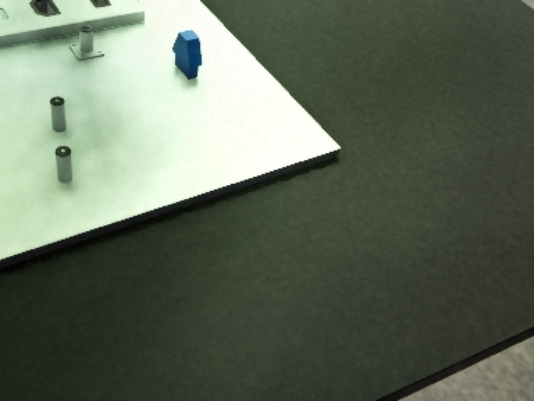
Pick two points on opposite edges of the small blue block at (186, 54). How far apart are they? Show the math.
Actual size ~ 2.9 cm
Opposite edges: (184, 30), (190, 79)
Size in pixels = sqrt((190 - 184)**2 + (79 - 30)**2) = 49 px
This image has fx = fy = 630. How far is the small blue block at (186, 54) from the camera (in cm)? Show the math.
Depth = focal length * actual size / size in pixels = 630 * 2.9 / 49 = 37.3 cm
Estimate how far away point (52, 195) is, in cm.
31.4
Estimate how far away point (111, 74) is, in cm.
38.9
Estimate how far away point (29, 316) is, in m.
0.273
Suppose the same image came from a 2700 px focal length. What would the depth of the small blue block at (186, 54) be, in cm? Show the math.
Depth = focal length * actual size / size in pixels = 2700 * 2.9 / 49 = 159.8 cm
